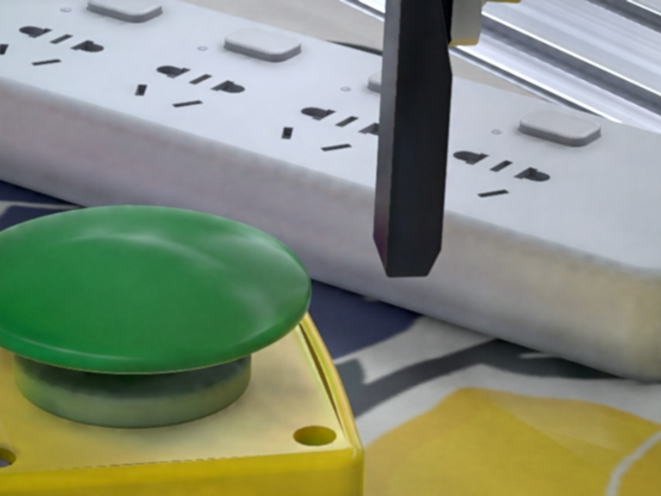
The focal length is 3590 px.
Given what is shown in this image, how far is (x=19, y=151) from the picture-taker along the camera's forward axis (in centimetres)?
84.8

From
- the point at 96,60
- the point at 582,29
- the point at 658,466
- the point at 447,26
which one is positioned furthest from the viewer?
the point at 582,29

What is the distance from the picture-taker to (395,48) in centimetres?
59.4

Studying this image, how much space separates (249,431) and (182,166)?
22.3 cm

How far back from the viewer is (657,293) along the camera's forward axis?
0.757 meters

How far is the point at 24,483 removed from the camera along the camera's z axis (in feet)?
1.921

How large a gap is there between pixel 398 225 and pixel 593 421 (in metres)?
0.158

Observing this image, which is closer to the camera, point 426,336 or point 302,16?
point 426,336

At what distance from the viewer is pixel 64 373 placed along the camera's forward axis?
607mm

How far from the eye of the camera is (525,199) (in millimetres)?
788

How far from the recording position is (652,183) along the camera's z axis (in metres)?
0.798

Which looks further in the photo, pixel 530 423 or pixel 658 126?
pixel 658 126

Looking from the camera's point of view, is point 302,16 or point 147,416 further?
point 302,16

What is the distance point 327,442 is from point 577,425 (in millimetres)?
154

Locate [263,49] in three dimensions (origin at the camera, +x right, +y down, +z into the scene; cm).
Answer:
(-1.6, -4.8, 85.9)

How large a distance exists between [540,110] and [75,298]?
25.6 centimetres

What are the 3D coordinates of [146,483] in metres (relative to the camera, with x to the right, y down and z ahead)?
(-0.030, 0.039, 0.589)

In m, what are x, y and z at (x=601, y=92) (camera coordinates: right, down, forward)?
(0.070, -0.040, 0.925)

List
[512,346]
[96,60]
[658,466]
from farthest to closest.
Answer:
1. [96,60]
2. [512,346]
3. [658,466]

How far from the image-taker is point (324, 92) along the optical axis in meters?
0.842

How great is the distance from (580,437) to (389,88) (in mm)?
164

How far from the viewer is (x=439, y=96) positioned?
596 mm

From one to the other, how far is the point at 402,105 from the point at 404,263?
0.030 metres
